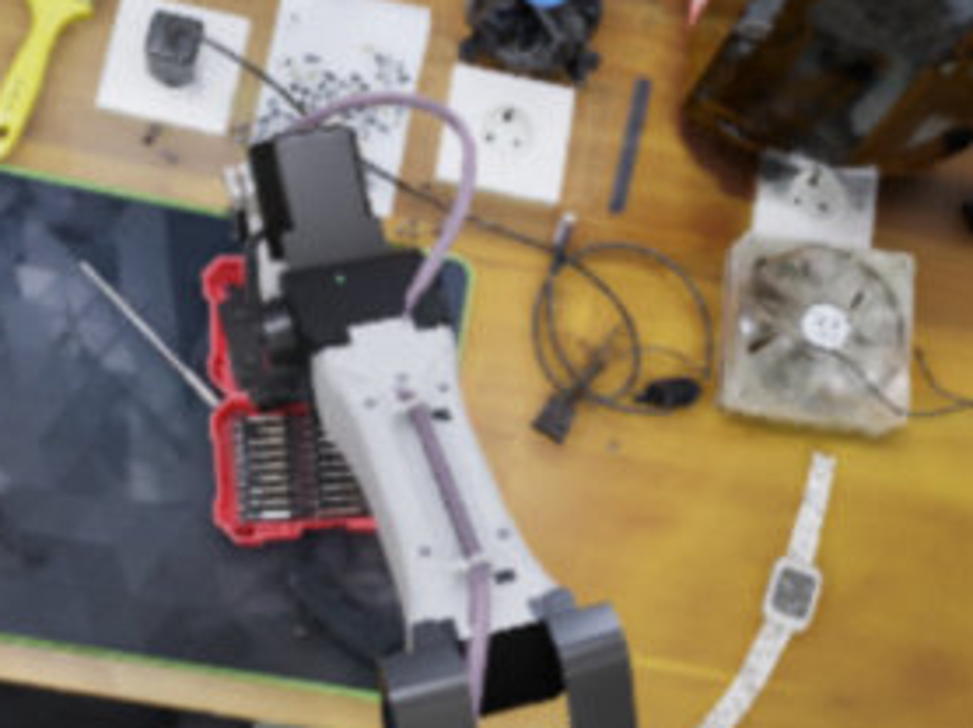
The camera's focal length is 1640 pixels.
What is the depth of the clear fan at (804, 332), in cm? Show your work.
Physical size ≈ 12.7 cm
Edge pixels: (721, 326), (909, 340)
Size in the image = sqrt((909 - 721)^2 + (340 - 326)^2) = 189 px
Depth = focal length * physical size / size in the image = 1640 * 12.7 / 189 = 110.2 cm
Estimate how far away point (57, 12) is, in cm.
106.9
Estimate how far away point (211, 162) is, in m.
1.080
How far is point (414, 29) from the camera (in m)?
1.125
